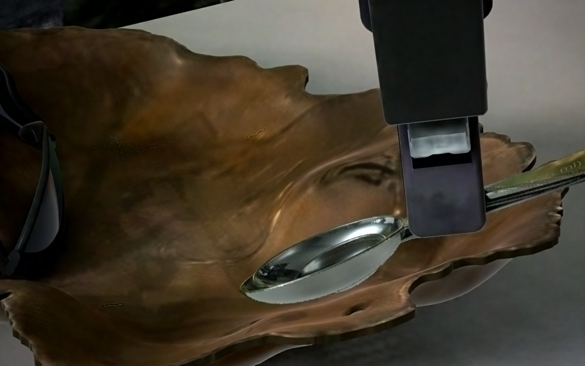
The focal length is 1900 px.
need distance the spot at [351, 347] to the black sunglasses at [20, 261]
Answer:
The direct distance between the spot at [351, 347] and the black sunglasses at [20, 261] works out to 5.0 in.
How far is the spot at [186, 1] from where the picture was taken?
Answer:
From the look of it, the spot at [186, 1] is 54.5 in from the camera.
Need depth of the black sunglasses at [20, 261] from the camera.
Answer:
The camera sees the black sunglasses at [20, 261] at a depth of 27.6 in.
i need the depth for the spot at [517, 211]
Answer:
The spot at [517, 211] appears at a camera distance of 26.8 in.
the depth at the spot at [351, 347]?
Answer:
Measured from the camera, the spot at [351, 347] is 26.9 in away.
How much distance separates the camera from the spot at [104, 305]?
Answer:
From the look of it, the spot at [104, 305] is 27.3 in from the camera.
